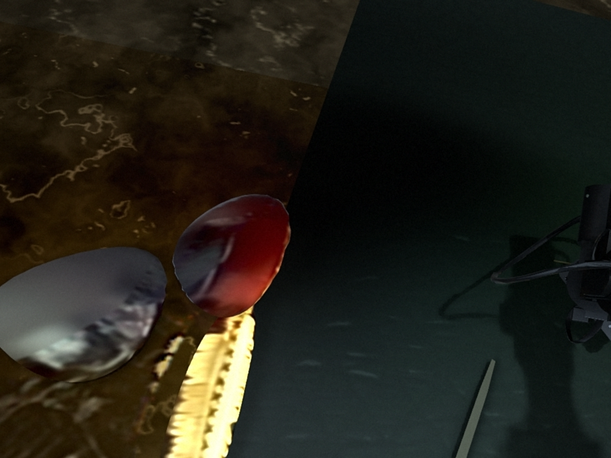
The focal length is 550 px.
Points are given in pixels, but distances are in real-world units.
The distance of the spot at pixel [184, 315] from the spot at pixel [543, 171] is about 557 mm.
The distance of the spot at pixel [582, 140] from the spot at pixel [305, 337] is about 561 mm.
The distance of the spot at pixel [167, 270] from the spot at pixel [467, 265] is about 376 mm.
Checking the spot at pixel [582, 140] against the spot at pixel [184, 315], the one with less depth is the spot at pixel [184, 315].
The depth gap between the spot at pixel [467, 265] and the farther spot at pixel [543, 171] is 109 mm.
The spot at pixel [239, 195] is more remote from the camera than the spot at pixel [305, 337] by 105 mm.
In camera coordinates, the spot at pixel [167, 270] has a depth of 658 mm.
